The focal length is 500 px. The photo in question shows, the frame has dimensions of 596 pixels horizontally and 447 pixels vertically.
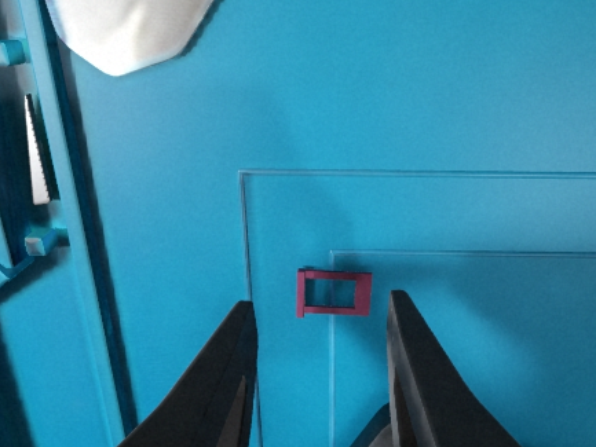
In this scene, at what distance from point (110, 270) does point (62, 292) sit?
0.050ft

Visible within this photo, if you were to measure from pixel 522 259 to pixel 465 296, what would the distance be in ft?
0.06

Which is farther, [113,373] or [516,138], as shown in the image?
[113,373]

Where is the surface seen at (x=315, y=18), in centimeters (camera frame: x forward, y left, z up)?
(10.2, -0.4, 4.3)

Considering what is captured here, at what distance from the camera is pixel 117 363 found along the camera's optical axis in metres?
0.14

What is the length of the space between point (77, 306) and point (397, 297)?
86 millimetres

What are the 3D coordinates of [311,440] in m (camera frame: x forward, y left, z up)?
(0.150, -0.005, -0.064)

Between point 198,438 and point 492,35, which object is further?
point 492,35

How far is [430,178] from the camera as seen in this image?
113 millimetres

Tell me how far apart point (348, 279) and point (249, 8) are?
67mm

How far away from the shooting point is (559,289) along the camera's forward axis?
122 mm

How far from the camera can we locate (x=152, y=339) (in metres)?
0.14

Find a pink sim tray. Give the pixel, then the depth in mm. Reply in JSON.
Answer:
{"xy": [362, 277], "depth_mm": 123}

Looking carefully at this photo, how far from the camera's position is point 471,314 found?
0.13 m

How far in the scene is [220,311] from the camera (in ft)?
0.44

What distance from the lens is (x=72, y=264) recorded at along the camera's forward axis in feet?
0.43

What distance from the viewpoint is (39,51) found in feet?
0.35

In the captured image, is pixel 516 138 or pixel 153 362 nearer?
pixel 516 138

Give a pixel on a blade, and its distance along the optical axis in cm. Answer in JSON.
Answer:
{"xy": [39, 164], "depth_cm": 11.8}
